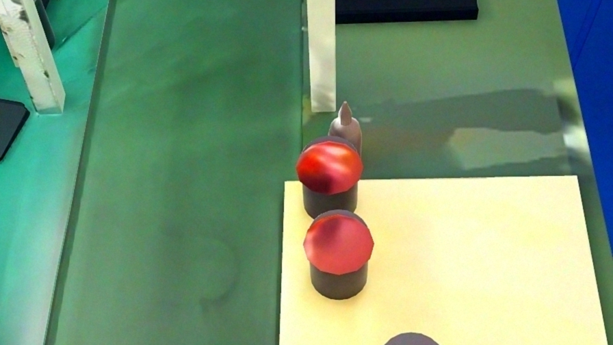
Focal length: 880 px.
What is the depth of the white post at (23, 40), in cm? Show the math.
Real size ≈ 5.7 cm
Endpoints: (7, 46), (44, 33)
Size in pixels = sqrt((44 - 7)^2 + (46 - 33)^2) = 39 px
Depth = focal length * real size / size in pixels = 880 * 5.7 / 39 = 128.6 cm
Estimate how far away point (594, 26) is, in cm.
238.2
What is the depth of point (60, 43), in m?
1.432
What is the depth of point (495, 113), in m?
1.285
